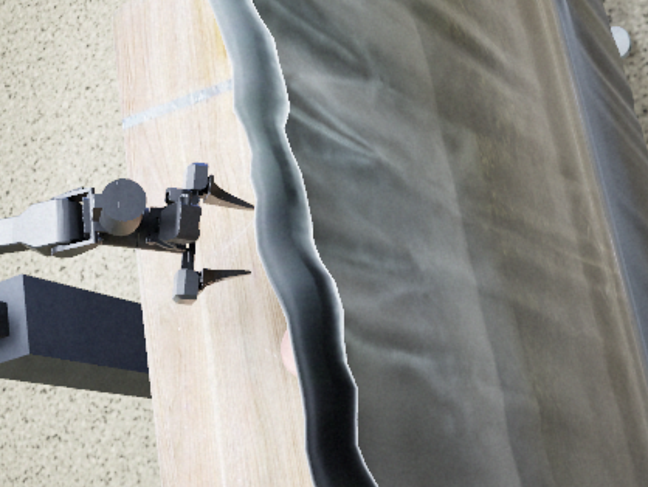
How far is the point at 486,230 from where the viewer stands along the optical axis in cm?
109.4

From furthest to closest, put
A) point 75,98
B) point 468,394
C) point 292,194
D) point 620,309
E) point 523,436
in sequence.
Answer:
point 75,98, point 620,309, point 523,436, point 468,394, point 292,194

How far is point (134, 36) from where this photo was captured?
1.945 meters

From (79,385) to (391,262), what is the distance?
1448mm

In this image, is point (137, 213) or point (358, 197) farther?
point (137, 213)

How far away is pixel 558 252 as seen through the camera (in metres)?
1.280

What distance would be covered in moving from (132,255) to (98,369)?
2.884 ft

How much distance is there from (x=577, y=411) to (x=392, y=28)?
42.7 cm

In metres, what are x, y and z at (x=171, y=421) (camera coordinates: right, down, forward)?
(-0.231, 0.268, 1.757)

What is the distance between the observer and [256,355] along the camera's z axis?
1709mm

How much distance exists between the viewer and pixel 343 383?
0.652 meters

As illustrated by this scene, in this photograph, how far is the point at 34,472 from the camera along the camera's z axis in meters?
2.967

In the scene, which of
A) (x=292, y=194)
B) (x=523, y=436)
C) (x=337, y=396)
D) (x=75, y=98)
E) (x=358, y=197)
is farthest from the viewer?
(x=75, y=98)

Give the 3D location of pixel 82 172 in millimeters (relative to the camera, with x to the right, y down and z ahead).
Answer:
(-644, -188, 3091)

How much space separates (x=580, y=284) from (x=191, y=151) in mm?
753

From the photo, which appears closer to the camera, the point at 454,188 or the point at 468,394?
the point at 468,394

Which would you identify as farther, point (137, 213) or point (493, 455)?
point (137, 213)

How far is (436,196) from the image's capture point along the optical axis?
1001mm

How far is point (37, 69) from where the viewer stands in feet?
10.650

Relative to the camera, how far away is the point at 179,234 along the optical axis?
1.474m

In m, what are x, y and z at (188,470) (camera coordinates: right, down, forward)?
(-0.201, 0.337, 1.725)

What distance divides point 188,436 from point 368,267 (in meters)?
0.973

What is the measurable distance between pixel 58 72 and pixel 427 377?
2.558m
